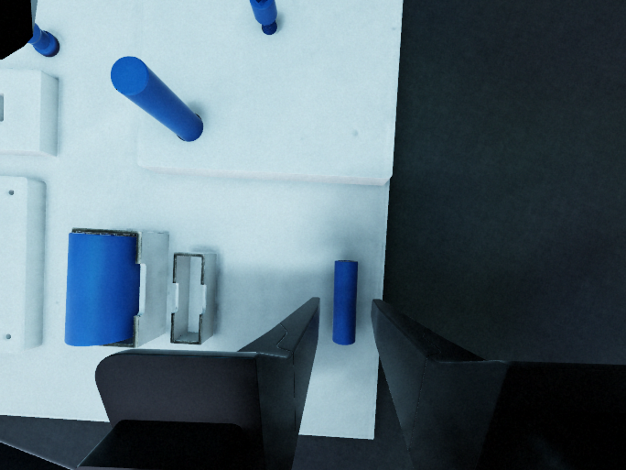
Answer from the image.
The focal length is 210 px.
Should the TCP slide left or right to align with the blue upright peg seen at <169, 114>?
left
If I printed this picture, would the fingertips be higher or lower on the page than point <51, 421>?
higher
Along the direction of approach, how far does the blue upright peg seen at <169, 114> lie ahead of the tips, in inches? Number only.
0.7
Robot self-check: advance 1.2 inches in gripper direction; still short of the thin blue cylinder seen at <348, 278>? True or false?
false
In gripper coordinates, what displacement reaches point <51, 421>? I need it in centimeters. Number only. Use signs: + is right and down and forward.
-20.6, 9.9, 0.9
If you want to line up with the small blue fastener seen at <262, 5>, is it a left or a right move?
left
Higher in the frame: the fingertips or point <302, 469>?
the fingertips
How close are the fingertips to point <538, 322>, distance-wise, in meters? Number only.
0.138
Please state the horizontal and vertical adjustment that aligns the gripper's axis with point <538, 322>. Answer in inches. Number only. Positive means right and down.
5.2, 1.0
